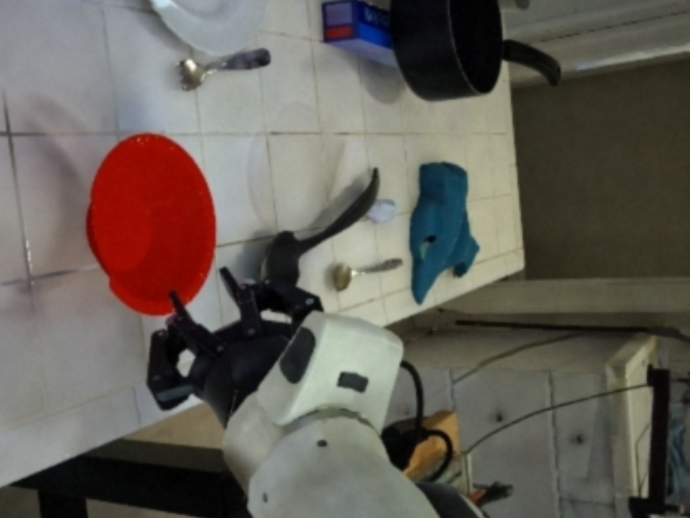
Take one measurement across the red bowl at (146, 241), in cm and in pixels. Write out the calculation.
Physical size ~ 14.9 cm
Opposite edges: (150, 132), (150, 315)
Size in the image = 315 - 132 = 183 px
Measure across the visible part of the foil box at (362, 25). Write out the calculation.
Physical size ~ 6.9 cm
Opposite edges: (354, 52), (371, 1)
Size in the image = sqrt((371 - 354)**2 + (52 - 1)**2) = 54 px
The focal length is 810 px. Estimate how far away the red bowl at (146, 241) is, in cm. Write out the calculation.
Depth = focal length * physical size / size in the image = 810 * 14.9 / 183 = 66.0 cm
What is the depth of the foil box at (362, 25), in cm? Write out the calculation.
Depth = focal length * physical size / size in the image = 810 * 6.9 / 54 = 103.5 cm
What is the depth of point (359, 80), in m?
1.049
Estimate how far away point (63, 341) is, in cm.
64.3
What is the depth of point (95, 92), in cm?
68.1
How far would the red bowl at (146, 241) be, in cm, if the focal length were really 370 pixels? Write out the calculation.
Depth = focal length * physical size / size in the image = 370 * 14.9 / 183 = 30.1 cm
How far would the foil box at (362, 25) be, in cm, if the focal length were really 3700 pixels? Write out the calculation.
Depth = focal length * physical size / size in the image = 3700 * 6.9 / 54 = 472.8 cm
